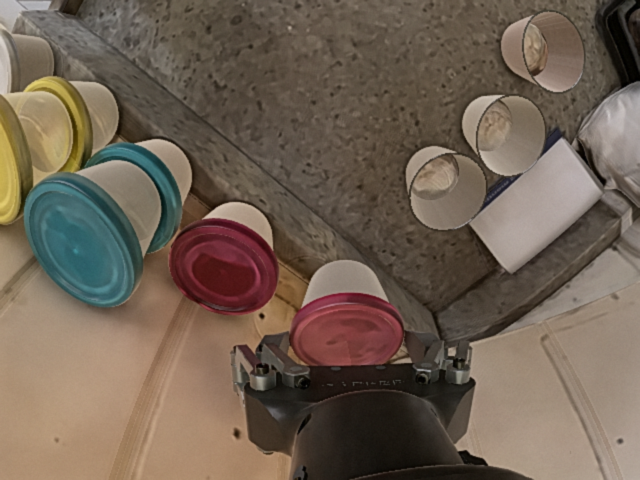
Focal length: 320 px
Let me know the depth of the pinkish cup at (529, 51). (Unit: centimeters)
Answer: 21.8 centimeters
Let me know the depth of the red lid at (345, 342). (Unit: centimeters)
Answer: 21.2 centimeters
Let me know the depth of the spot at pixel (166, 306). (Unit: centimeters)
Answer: 20.2 centimeters
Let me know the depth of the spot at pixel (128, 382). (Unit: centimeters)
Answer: 14.6 centimeters
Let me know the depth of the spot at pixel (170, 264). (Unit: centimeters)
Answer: 20.6 centimeters
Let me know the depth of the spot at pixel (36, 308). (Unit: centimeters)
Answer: 12.5 centimeters
